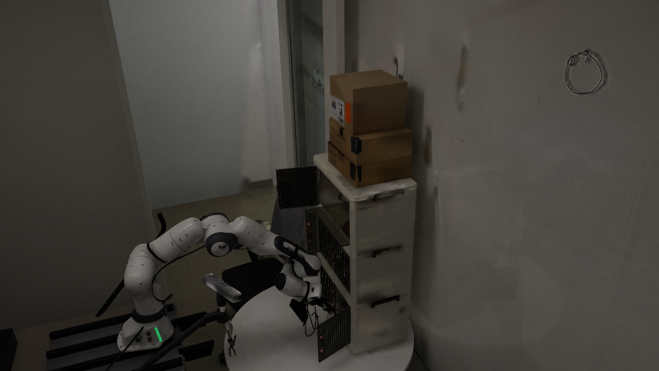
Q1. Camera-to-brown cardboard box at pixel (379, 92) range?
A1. Maybe 1.95 meters.

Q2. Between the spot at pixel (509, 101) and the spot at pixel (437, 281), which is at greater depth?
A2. The spot at pixel (437, 281) lies farther out.

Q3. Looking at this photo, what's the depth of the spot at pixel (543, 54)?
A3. Close to 1.40 meters.

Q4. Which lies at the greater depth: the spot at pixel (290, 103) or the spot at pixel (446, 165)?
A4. Probably the spot at pixel (290, 103).

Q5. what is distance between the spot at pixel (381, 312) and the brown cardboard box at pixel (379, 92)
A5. I'd say 0.99 meters.

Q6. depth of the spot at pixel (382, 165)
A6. Depth: 2.02 meters.

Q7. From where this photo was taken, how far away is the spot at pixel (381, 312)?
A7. 2.26 meters from the camera.

